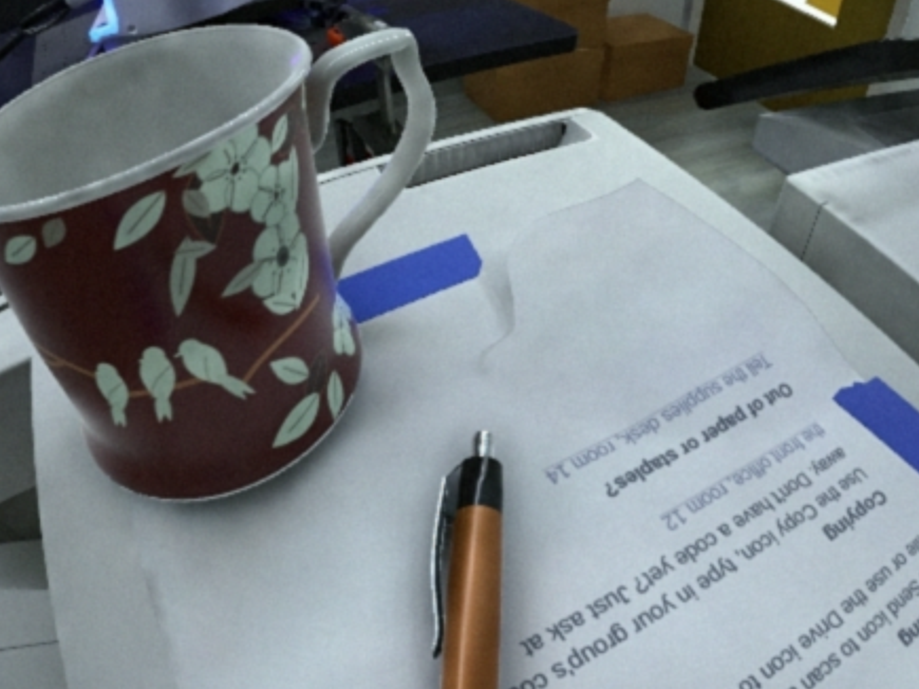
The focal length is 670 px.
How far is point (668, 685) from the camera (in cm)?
13.8
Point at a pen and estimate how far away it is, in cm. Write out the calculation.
Position in the image: (478, 565)
Endpoints: (441, 667), (500, 668)
Apparent size = √((500 − 441)² + (668 − 667)²) = 59 px
Physical size ≈ 1.2 cm
Depth = focal length × physical size ÷ apparent size = 670 × 1.2 ÷ 59 = 13.6 cm
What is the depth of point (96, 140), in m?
0.154
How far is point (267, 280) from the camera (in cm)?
13.6
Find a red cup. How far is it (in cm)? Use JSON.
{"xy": [125, 256], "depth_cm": 10.8}
